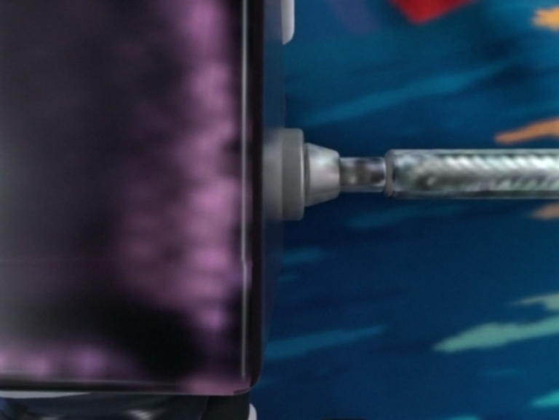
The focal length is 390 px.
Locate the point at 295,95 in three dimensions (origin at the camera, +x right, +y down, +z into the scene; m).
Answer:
(0.004, -0.031, 0.106)

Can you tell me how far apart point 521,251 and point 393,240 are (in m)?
0.035

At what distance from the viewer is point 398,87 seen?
0.339 feet

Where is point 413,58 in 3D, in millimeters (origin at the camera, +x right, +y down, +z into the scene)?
(36, -40, 103)

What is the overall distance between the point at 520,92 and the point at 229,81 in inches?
4.12

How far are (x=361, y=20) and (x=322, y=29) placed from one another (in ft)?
0.035

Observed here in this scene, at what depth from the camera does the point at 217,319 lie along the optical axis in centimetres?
2.2

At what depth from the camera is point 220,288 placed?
0.071ft

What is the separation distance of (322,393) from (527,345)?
2.25 inches

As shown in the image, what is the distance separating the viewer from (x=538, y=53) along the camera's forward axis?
0.096 meters

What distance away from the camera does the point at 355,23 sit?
104mm

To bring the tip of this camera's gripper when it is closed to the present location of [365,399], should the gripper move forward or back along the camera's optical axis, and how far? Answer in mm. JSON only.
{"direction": "forward", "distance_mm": 20}

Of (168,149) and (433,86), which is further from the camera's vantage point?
(433,86)

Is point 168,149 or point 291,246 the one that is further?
point 291,246

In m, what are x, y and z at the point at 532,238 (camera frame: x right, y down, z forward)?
(0.069, 0.008, 0.105)

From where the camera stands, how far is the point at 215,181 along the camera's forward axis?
0.022 meters

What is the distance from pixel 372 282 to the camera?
105 mm

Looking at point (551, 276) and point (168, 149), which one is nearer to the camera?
point (168, 149)

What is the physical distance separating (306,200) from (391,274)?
0.039 metres

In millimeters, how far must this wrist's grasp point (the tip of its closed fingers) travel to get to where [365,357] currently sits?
34

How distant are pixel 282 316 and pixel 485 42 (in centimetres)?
8.9

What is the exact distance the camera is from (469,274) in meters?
0.106

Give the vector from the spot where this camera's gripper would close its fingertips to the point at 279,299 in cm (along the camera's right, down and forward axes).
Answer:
(0.2, -2.8, 1.9)

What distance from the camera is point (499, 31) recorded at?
0.096 meters
